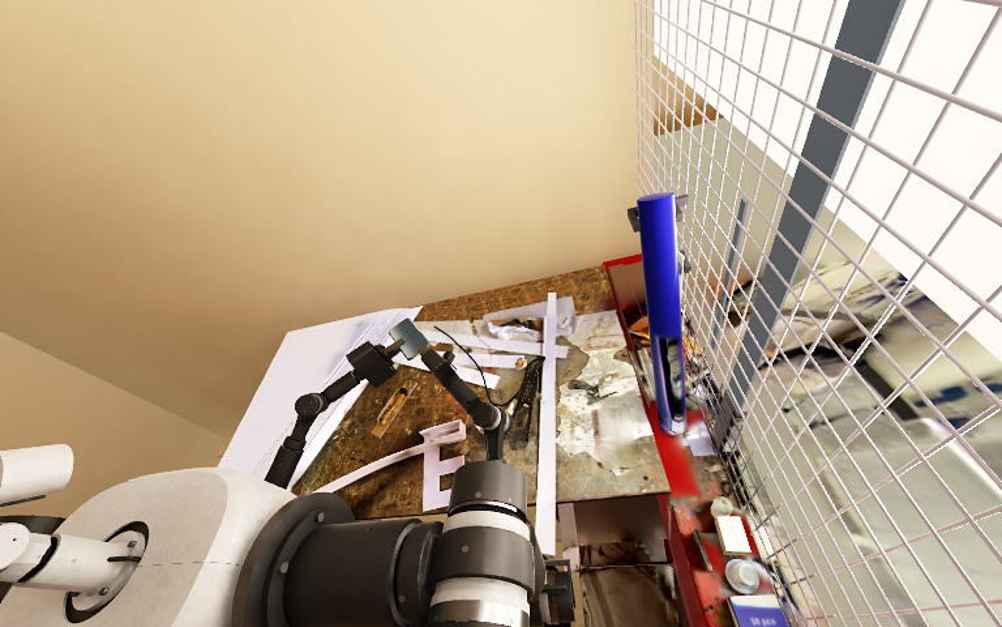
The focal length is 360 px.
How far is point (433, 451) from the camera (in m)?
1.083
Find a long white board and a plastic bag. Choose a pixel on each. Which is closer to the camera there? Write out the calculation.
Long white board: at (547, 515), depth ≈ 87.8 cm
Plastic bag: at (522, 321), depth ≈ 130.0 cm
Depths: 87.8 < 130.0
Answer: long white board
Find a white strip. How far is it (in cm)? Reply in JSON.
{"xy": [516, 348], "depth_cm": 124.4}
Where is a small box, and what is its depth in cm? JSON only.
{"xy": [736, 545], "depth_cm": 75.1}
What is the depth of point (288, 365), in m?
1.515
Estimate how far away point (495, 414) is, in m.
0.819
